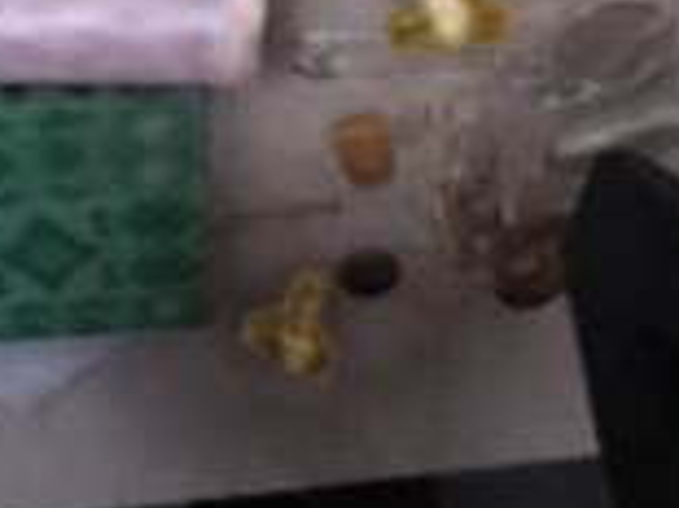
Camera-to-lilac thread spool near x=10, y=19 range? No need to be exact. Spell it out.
Eleven centimetres
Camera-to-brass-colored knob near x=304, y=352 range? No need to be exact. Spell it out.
Eighteen centimetres
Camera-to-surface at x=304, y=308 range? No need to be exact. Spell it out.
Eighteen centimetres
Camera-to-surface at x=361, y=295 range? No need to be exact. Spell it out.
Nineteen centimetres
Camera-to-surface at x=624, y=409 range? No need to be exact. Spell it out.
Nine centimetres
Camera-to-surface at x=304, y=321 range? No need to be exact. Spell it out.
Eighteen centimetres
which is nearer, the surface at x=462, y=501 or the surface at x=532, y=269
The surface at x=532, y=269
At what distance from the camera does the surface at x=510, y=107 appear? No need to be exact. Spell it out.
Sixteen centimetres
